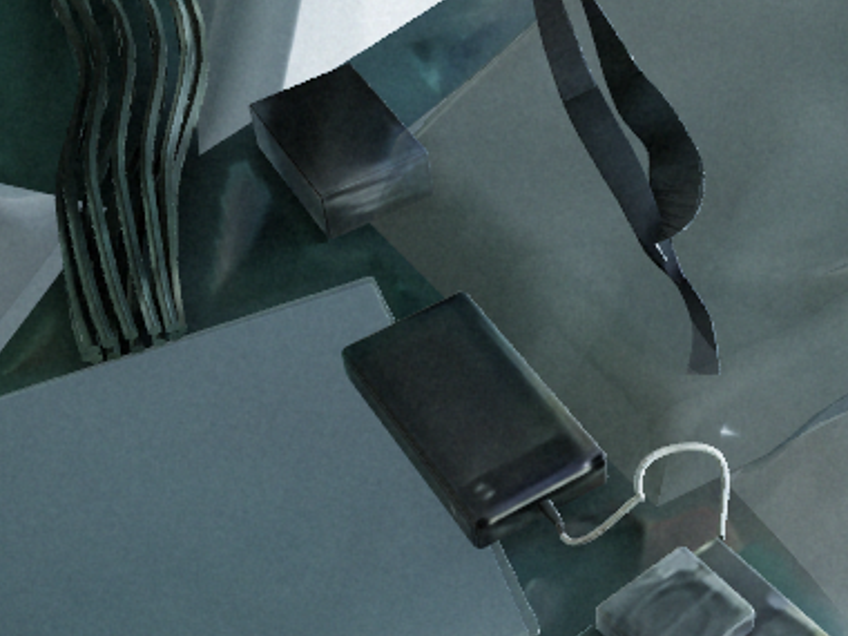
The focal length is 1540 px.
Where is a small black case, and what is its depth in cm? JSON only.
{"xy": [331, 126], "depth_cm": 98.5}
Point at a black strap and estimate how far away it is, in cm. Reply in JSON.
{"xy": [648, 219], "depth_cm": 82.3}
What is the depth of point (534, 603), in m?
0.787
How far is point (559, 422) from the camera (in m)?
0.826
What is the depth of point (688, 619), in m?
0.714
